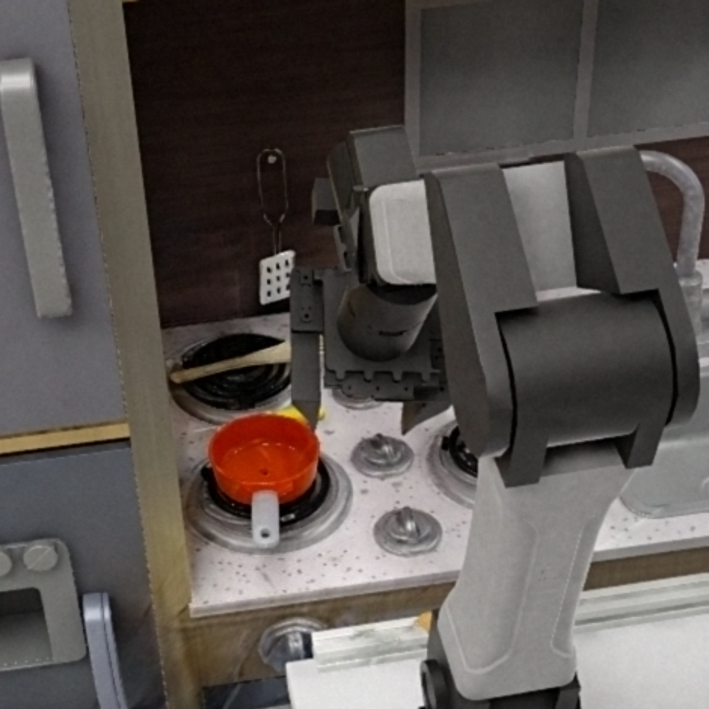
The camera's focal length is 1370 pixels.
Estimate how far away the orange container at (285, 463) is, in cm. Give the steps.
Actual size ≈ 8.4 cm
Edges: (231, 496), (319, 443)
Size in the image = √((319 − 231)² + (496 − 443)²) = 103 px
Distance from the camera = focal length × actual size / size in the image = 1370 × 8.4 / 103 = 111.7 cm
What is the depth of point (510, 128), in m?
1.27
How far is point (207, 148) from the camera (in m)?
1.25
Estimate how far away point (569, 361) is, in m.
0.56
